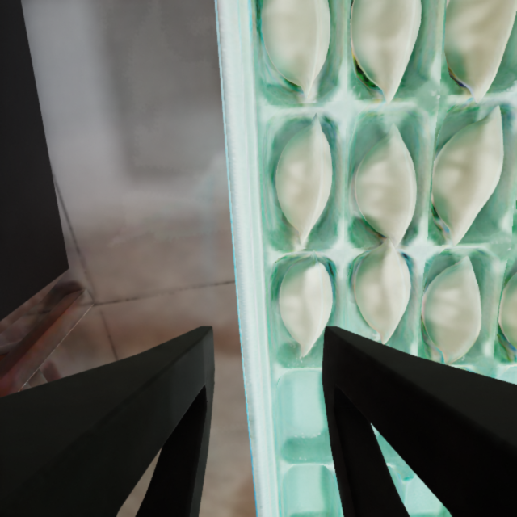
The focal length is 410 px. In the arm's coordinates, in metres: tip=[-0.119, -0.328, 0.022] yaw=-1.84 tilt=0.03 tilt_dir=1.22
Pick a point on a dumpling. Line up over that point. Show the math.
Dumpling: at (297, 31)
Where the gripper would land: (270, 236)
Gap right in the image ~ 0.009 m
Gap up in the image ~ 0.080 m
Image right, in the arm's axes = (cos(yaw), sin(yaw)) = (cos(-1.84), sin(-1.84)) = (-0.266, -0.964)
Image up, in the arm's axes = (-sin(yaw), cos(yaw)) = (0.964, -0.266)
Move = gap right * image right + gap up * image up = 0.009 * (-0.266, -0.964) + 0.080 * (0.964, -0.266) = (0.075, -0.030) m
Goal = tip + move = (-0.119, -0.328) + (0.075, -0.030) = (-0.044, -0.358) m
Distance to move = sqrt(0.075**2 + (-0.030)**2) = 0.081 m
Already lined up (within 0.02 m)? 0.081 >= 0.02, so no
